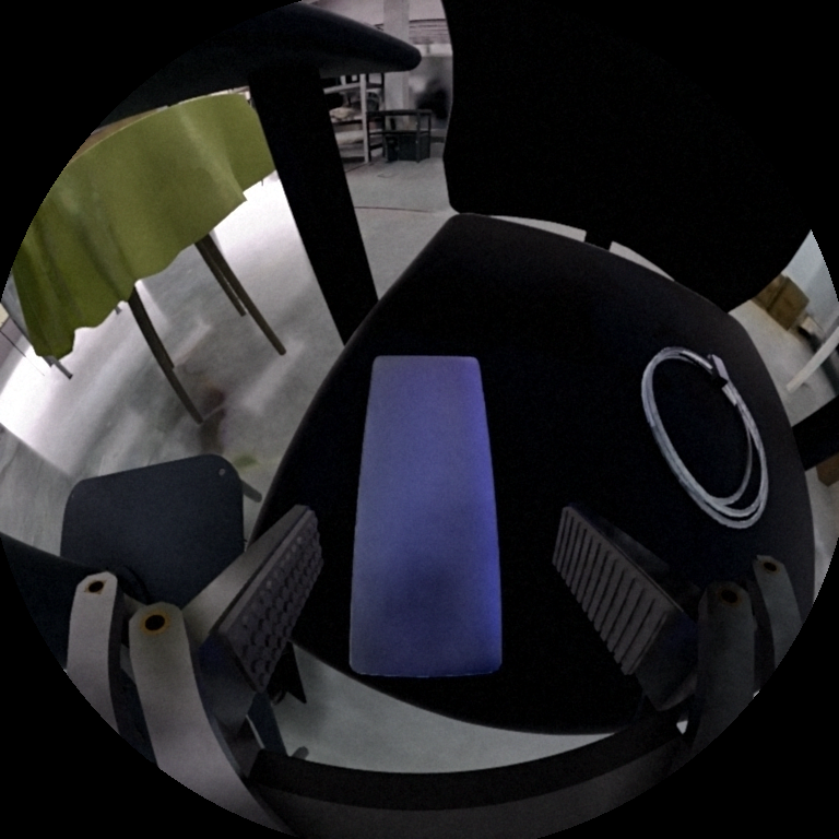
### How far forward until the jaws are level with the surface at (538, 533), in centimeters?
2.2

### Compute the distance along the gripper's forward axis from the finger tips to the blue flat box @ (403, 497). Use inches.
0.7

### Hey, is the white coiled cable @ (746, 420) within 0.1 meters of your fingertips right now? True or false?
False

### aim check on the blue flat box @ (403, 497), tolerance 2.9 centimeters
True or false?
True

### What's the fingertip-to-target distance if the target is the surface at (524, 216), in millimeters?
410

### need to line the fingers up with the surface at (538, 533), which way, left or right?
right

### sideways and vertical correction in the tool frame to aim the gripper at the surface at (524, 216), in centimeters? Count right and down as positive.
(13.6, -27.5)

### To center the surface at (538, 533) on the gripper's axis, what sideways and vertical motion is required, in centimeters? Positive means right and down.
(4.7, 1.9)

